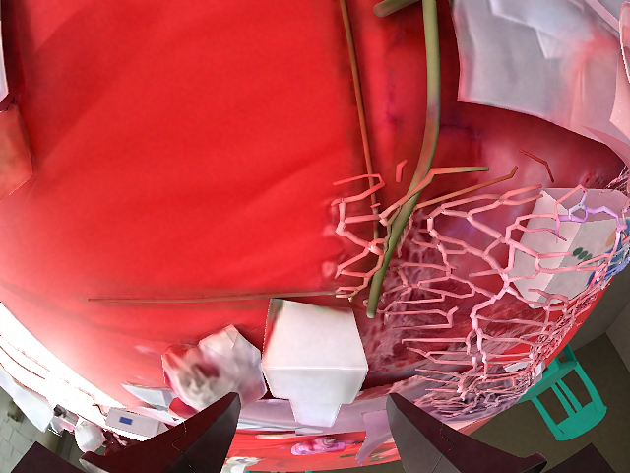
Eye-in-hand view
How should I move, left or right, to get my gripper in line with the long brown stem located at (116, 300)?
Left
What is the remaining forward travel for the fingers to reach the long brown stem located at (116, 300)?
0.042 m
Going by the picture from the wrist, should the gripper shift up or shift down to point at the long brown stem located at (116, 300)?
Up
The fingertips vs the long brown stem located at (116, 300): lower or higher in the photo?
Lower
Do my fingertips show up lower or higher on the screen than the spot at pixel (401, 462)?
Higher
